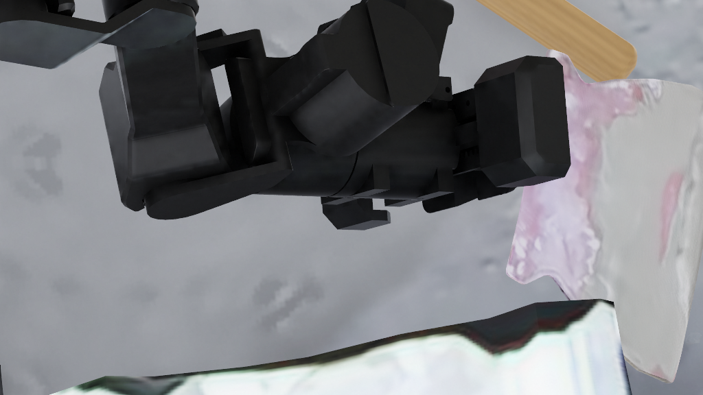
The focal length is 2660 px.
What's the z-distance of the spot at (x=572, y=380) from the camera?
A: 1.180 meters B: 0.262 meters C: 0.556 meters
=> A
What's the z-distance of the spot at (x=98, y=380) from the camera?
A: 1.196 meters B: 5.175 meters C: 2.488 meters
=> A
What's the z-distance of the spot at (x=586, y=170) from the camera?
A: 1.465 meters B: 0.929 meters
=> A
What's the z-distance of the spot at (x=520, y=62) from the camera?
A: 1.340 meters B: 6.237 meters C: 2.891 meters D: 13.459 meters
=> A
